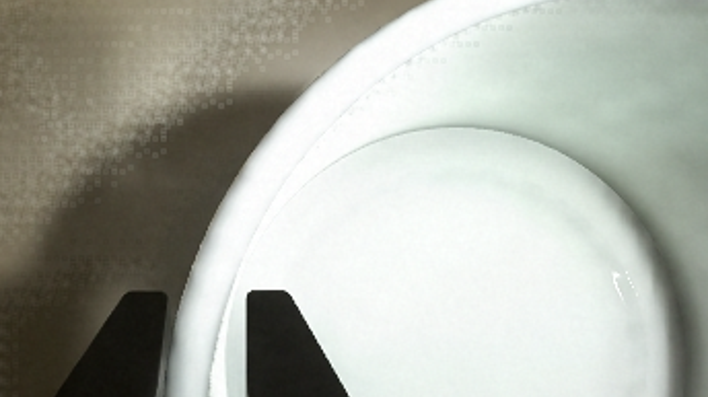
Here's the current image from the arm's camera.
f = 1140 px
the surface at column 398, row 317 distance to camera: 17 cm
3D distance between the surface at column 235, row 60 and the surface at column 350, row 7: 2 cm
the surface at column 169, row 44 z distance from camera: 20 cm
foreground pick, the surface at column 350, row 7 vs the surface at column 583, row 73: The surface at column 583, row 73
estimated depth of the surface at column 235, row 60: 21 cm
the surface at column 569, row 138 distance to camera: 17 cm
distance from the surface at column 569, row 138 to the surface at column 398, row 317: 4 cm
